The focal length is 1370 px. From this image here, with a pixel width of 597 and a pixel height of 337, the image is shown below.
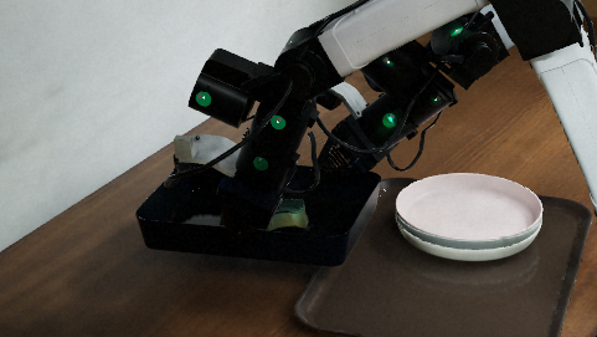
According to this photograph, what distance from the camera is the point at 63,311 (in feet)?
5.17

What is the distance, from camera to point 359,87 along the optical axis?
2.20 meters

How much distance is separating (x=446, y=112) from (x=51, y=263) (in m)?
0.71

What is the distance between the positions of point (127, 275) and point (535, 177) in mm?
601

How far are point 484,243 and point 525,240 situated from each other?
61mm

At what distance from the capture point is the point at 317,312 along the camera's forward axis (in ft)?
5.13

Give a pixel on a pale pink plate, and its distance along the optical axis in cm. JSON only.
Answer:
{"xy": [454, 207], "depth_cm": 176.4}

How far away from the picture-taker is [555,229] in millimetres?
1748

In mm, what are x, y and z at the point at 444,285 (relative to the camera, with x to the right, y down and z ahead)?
(174, 139, 1620)

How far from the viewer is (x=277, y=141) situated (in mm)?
1465

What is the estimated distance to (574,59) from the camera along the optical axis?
135.1 cm

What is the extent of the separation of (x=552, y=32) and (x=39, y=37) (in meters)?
0.67

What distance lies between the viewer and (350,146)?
1591 mm

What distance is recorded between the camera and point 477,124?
2.06 meters

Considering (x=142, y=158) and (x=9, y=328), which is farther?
(x=142, y=158)

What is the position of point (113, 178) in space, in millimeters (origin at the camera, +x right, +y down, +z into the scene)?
(-255, 14, 1897)
